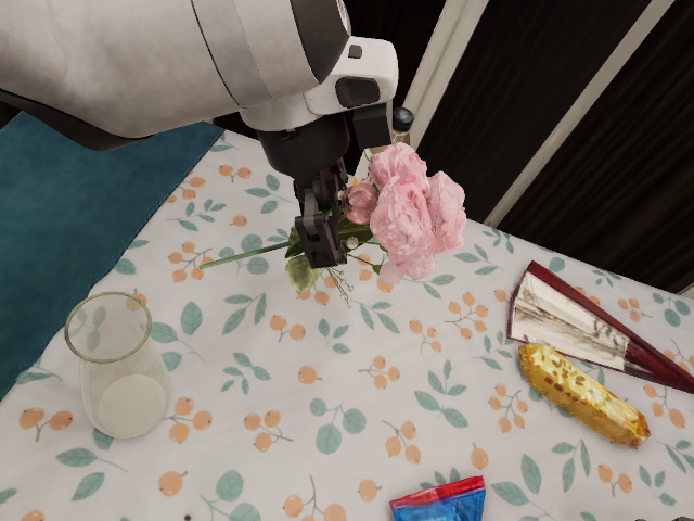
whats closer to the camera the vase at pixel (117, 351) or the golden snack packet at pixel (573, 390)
vase
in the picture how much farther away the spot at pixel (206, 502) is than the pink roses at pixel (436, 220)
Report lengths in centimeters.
10.1
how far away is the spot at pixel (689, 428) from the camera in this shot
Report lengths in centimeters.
73.9
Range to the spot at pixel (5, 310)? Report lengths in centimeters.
59.3
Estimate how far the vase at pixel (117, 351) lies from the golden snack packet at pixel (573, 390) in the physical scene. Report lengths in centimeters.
59.3
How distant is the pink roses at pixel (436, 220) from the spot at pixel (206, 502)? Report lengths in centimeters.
38.8
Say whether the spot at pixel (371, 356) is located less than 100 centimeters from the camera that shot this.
Yes
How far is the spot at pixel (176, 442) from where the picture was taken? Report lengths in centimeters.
55.8
